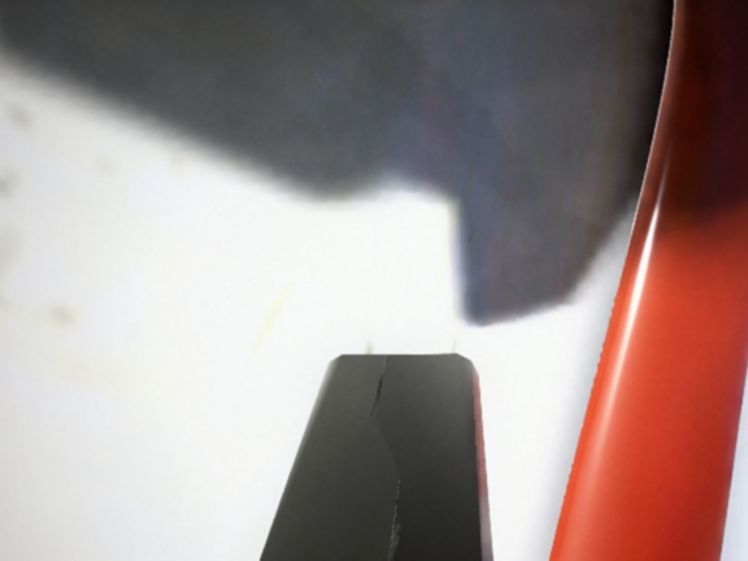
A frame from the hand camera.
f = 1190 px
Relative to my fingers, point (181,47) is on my left.
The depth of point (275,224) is 108 mm.
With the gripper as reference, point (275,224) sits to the left.
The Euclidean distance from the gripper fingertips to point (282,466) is 32 mm.
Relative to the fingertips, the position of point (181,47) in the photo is higher.
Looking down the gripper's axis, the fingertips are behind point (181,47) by 21 mm.
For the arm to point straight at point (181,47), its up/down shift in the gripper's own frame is 30 mm up.
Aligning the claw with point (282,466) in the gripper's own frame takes 13 mm left and 11 mm down.
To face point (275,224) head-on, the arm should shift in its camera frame up.
